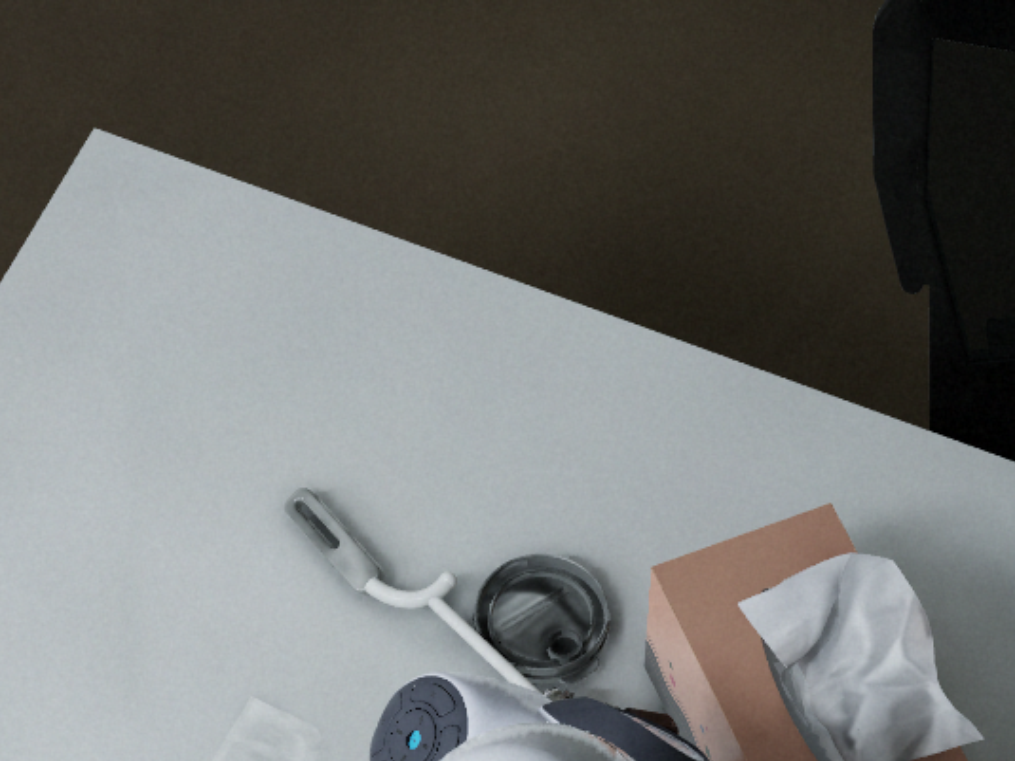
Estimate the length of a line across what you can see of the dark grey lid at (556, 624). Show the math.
Actual span ≈ 8.9 cm
Opposite edges: (498, 567), (599, 667)
Span in the image = √((599 - 498)² + (667 - 567)²) = 142 px
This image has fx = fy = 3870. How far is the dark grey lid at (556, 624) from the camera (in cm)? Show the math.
Depth = focal length · actual span / span in the image = 3870 · 8.9 / 142 = 242.6 cm
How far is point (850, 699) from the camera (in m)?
2.16
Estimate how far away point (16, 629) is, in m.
2.37
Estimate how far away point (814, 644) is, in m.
2.20
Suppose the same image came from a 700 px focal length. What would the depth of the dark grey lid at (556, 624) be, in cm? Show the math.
Depth = focal length · actual span / span in the image = 700 · 8.9 / 142 = 43.9 cm
